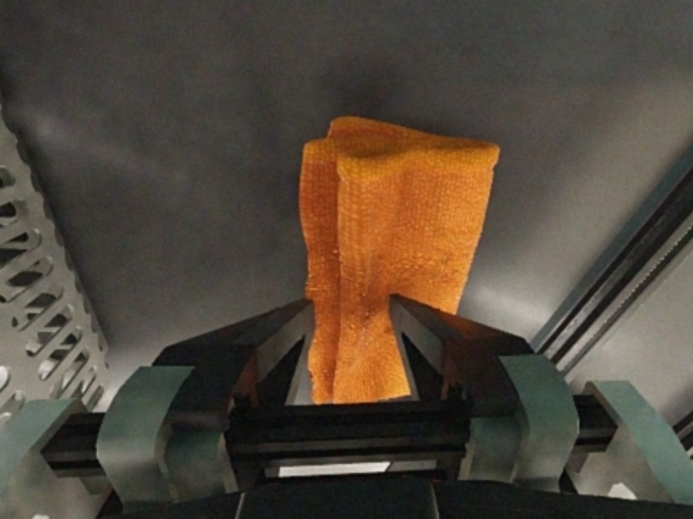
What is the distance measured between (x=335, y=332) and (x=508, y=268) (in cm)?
11.7

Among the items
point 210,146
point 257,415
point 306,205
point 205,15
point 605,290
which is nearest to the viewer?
point 257,415

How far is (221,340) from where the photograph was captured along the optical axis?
0.10 m

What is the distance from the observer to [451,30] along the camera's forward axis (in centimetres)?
15.2

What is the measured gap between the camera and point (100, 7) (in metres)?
0.16

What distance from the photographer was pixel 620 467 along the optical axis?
74mm

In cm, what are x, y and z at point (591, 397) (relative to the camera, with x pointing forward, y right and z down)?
(8.3, 6.4, 3.6)

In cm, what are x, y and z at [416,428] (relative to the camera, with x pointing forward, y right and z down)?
(7.8, 1.7, 4.0)

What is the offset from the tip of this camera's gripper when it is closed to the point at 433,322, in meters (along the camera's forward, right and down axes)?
(-0.052, 0.025, 0.001)

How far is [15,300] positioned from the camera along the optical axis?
0.16 metres

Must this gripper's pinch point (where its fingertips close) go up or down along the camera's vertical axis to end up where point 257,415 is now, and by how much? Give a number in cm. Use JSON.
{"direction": "down", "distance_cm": 1.8}

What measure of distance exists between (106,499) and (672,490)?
136 millimetres

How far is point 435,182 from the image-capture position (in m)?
0.13

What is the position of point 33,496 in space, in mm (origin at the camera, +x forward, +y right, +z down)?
(77, -65, 50)

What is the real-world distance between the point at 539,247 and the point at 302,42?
17.1 cm

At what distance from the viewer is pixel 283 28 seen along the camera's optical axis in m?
0.16

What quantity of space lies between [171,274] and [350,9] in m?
0.18

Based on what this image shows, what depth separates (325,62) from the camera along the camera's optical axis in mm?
162

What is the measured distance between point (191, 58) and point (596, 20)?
189mm

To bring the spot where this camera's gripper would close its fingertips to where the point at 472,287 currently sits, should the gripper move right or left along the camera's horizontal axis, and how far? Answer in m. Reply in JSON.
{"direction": "right", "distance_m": 0.078}

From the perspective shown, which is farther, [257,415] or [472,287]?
[472,287]

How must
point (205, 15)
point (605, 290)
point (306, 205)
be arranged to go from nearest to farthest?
point (306, 205)
point (205, 15)
point (605, 290)

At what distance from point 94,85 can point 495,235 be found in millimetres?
221

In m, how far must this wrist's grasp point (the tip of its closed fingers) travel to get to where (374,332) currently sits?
0.02

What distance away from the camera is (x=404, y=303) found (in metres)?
0.14

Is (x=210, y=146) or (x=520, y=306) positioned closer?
(x=210, y=146)

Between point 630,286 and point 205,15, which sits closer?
point 205,15
